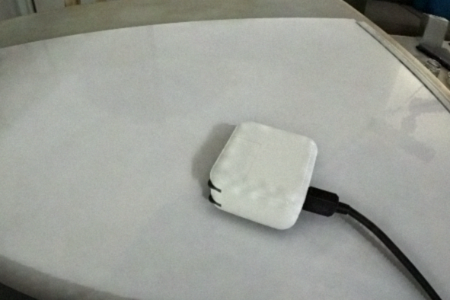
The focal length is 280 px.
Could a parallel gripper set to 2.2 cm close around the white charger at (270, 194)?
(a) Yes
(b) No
(b) No
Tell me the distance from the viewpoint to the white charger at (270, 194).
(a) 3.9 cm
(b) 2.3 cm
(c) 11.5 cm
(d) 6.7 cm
(c) 11.5 cm
